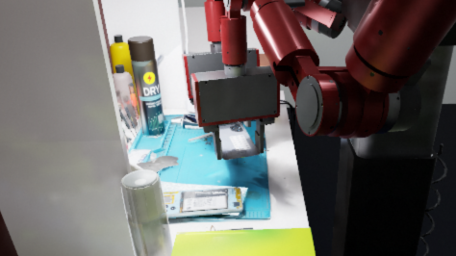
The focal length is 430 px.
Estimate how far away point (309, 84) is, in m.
0.530
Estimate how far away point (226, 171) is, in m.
0.875
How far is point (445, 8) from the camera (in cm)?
39.8
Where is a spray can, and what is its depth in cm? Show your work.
Pixel: (144, 88)
Edge pixels: (143, 61), (156, 136)
Span in pixels = √((156 - 143)² + (136 - 61)²) = 76 px
Real span ≈ 17.7 cm
Distance = focal length · real span / span in pixels = 430 · 17.7 / 76 = 100.1 cm
